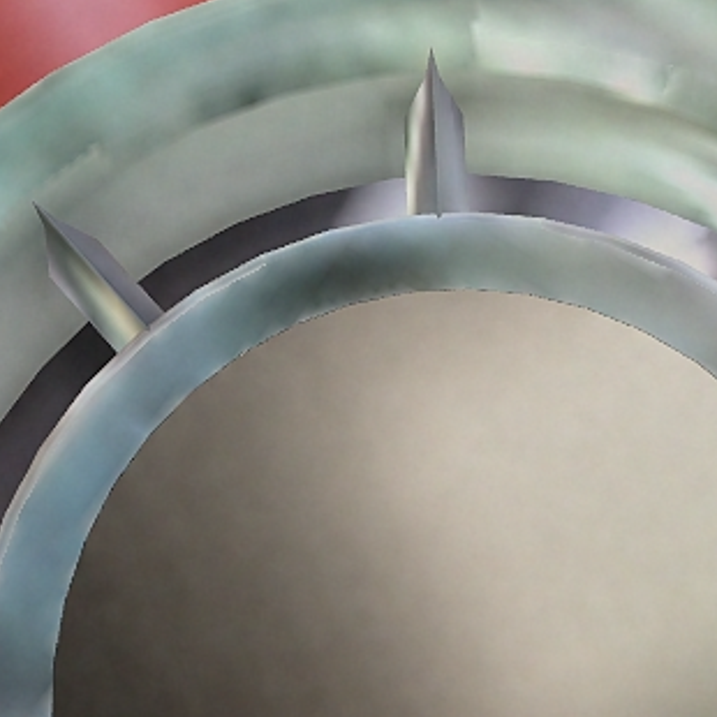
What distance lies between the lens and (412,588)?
0.048 m

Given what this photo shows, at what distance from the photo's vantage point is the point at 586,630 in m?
0.047

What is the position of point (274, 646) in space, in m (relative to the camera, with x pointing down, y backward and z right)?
(0.010, -0.048, -0.003)

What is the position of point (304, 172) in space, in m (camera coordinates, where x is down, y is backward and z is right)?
(-0.009, -0.064, -0.003)

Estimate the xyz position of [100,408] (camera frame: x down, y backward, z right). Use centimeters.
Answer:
(0.2, -5.2, -1.0)

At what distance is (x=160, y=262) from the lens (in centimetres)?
6.6

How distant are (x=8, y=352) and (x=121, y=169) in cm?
1.0

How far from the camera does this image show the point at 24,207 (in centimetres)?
5.6

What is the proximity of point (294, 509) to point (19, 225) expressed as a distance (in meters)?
0.017

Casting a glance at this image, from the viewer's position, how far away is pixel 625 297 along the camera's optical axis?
5.2cm

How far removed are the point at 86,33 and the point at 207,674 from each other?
0.996 feet

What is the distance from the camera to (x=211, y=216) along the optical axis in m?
0.064

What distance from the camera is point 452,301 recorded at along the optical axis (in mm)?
52

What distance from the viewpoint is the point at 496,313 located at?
5.1 centimetres

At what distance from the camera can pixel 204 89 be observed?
5.6cm

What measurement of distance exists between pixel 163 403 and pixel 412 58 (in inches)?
0.69

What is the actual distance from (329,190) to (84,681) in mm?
28

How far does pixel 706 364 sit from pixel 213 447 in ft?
0.061
